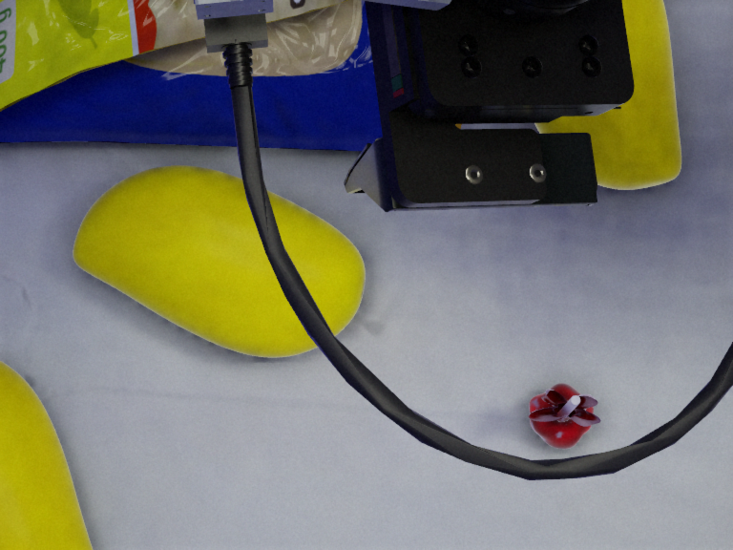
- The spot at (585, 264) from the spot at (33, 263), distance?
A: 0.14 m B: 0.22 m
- B
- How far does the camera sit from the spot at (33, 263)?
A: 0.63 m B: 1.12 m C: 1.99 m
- B
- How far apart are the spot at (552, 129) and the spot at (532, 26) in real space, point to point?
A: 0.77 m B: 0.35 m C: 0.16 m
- B
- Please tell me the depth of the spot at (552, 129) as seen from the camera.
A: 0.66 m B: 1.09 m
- B
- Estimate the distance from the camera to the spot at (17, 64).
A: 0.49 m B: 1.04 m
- B
